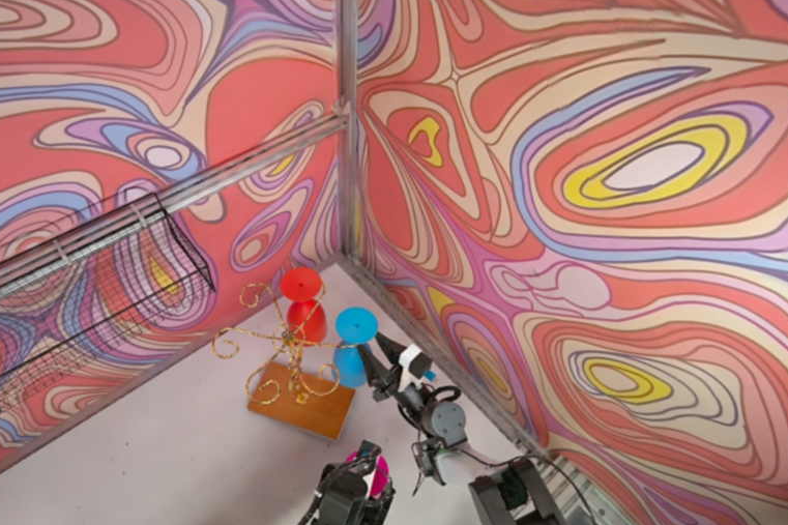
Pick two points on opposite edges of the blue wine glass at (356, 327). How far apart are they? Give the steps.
Real span ≈ 7.4 cm
Endpoints: (335, 322), (376, 332)
Apparent span = sqrt((376 - 335)^2 + (332 - 322)^2) = 42 px
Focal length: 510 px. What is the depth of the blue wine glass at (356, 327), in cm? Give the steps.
Depth = focal length * real span / apparent span = 510 * 7.4 / 42 = 89.9 cm
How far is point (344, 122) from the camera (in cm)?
106.2
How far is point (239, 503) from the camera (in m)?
1.028
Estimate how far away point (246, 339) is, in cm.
124.1
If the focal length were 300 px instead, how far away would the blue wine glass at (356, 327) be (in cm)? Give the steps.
Depth = focal length * real span / apparent span = 300 * 7.4 / 42 = 52.9 cm
